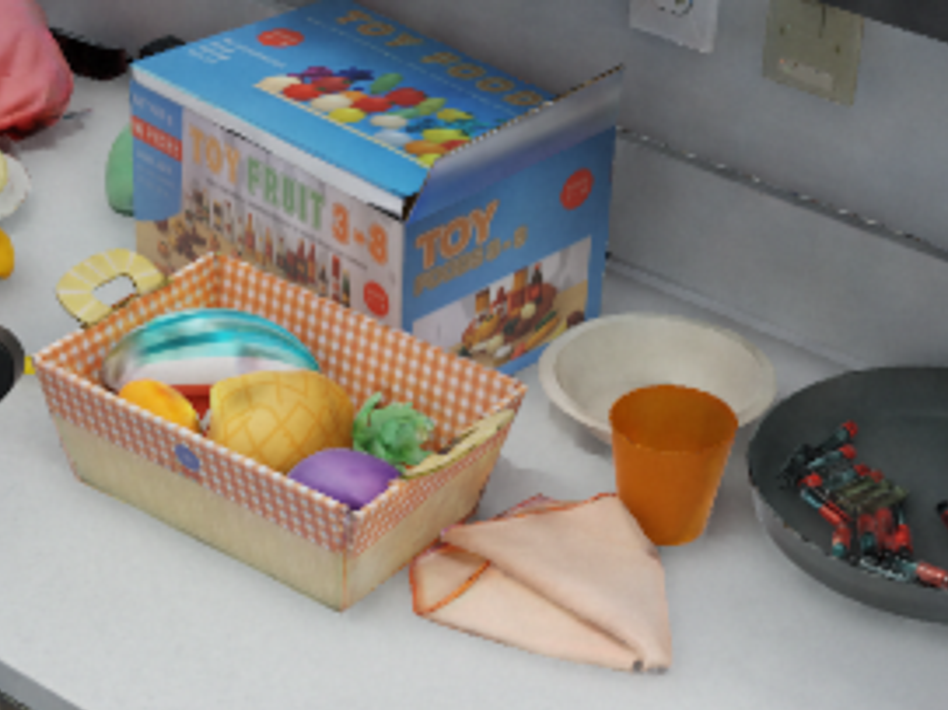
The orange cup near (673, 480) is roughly 0.2 feet across.
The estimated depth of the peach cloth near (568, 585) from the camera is 5.6 feet.
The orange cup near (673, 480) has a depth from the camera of 5.7 feet.
